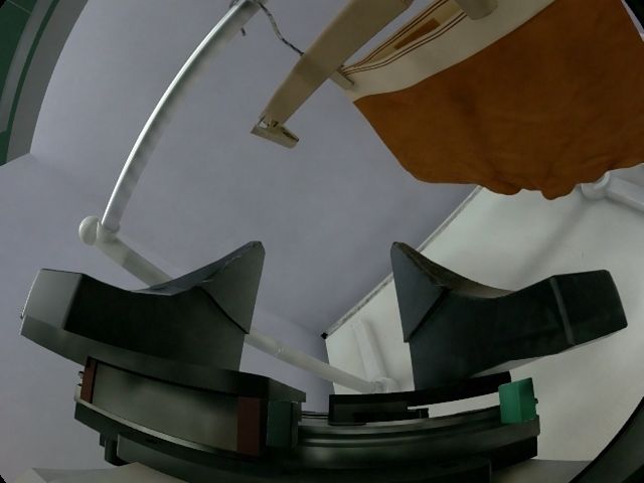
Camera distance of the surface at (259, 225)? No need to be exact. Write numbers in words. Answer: fifty-five centimetres
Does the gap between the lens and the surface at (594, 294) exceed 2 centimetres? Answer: yes
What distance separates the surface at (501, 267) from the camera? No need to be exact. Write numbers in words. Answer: forty centimetres
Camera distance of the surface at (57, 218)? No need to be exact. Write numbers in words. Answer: thirty-seven centimetres
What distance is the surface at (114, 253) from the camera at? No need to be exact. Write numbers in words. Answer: twenty-three centimetres
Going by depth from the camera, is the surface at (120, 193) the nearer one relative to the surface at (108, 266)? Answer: yes
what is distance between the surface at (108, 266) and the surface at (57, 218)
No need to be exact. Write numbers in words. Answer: sixteen centimetres
